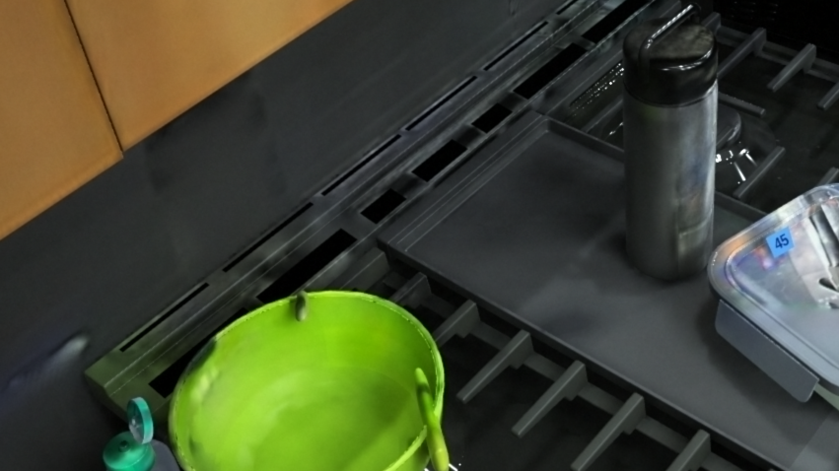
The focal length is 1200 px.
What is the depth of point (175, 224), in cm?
100.8
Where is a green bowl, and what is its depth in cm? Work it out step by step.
Location: (290, 412)
Endpoints: (172, 394), (442, 394)
Size in the image = 442 - 172 = 270 px
Actual size ≈ 19.6 cm
Distance = focal length × actual size / size in the image = 1200 × 19.6 / 270 = 87.1 cm
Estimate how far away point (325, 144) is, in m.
1.12
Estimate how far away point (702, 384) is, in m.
0.94
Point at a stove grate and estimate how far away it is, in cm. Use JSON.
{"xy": [620, 410], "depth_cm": 92.0}
